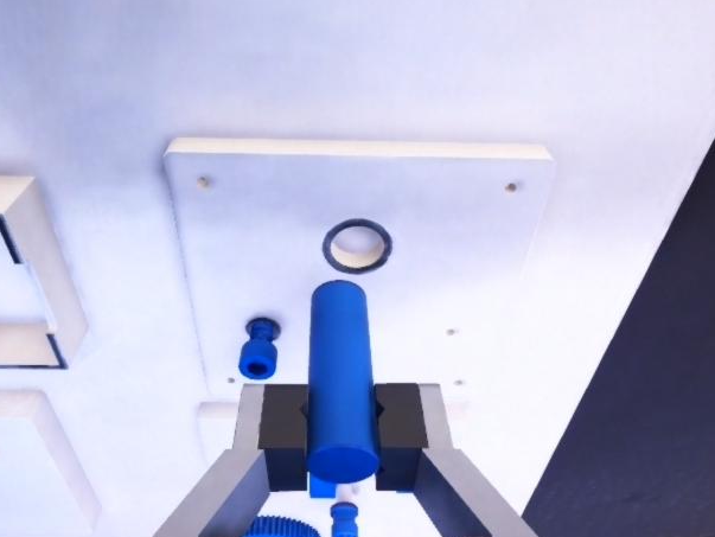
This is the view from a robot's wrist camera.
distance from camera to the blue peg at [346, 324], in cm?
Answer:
The blue peg at [346, 324] sits about 12.9 centimetres away.
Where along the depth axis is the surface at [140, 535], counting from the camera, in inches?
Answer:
Somewhere near 12.0 inches.
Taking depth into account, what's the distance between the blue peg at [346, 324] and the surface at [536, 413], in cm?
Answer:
14.9 centimetres
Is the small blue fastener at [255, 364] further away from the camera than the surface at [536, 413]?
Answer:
nope
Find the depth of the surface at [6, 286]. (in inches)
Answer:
I'd estimate 7.1 inches.
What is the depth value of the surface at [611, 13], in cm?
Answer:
Somewhere near 13.2 centimetres.
